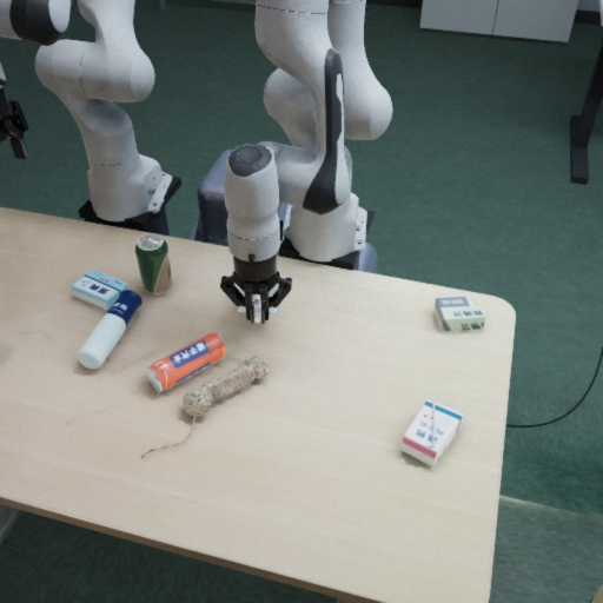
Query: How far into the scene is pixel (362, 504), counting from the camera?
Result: 1078 mm
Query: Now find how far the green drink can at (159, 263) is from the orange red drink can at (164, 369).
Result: 261 mm
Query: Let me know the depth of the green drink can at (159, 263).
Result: 1389 mm
